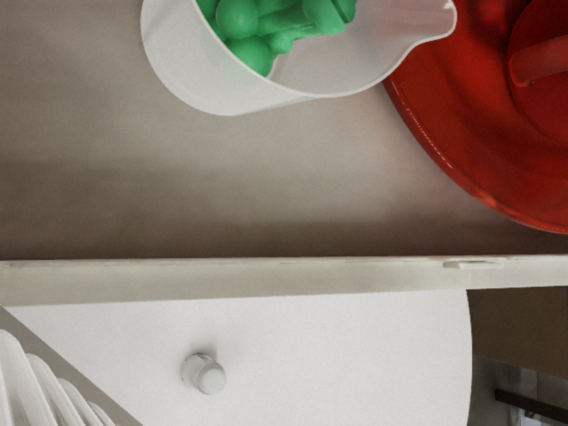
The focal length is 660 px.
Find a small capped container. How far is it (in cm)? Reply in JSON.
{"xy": [205, 375], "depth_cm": 75.5}
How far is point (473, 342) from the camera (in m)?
1.572
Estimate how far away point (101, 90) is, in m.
0.252
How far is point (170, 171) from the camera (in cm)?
26.2
